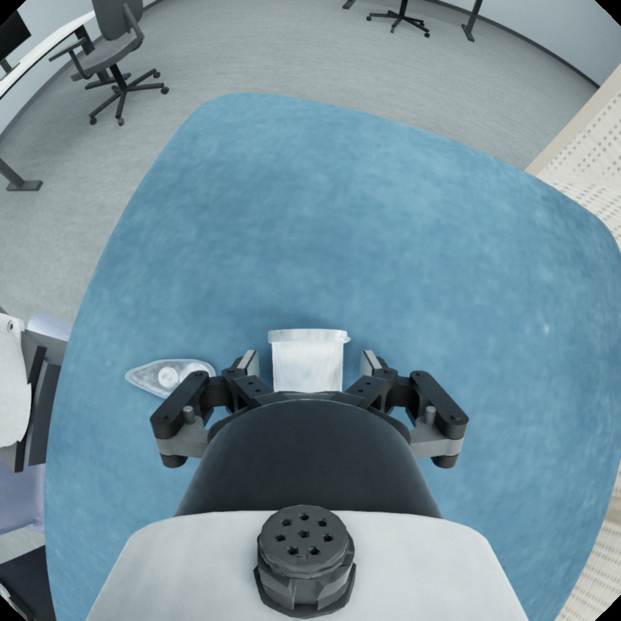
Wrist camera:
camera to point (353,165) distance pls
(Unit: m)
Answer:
0.284 meters
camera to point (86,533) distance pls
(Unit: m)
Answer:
0.176 meters
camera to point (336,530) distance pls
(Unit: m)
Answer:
0.021 meters
